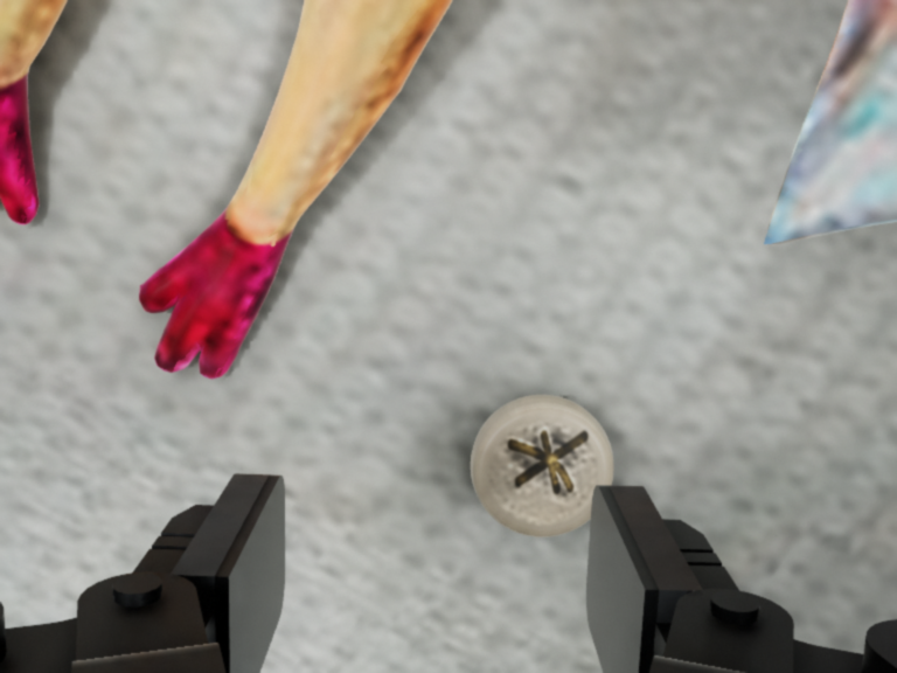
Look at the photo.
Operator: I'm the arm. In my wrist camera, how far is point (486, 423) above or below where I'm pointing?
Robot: up by 7 millimetres
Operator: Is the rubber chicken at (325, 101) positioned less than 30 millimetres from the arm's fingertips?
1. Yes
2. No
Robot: 2.
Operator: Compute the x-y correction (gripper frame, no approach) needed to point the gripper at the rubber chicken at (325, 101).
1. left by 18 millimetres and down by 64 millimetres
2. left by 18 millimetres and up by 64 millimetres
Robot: 2.
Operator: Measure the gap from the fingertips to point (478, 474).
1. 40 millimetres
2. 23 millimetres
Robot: 1.
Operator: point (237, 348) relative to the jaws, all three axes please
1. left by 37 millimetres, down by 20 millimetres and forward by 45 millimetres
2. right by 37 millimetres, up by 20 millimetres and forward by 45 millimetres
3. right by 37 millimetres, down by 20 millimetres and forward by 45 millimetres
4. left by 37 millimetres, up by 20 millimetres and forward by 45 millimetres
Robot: 4.
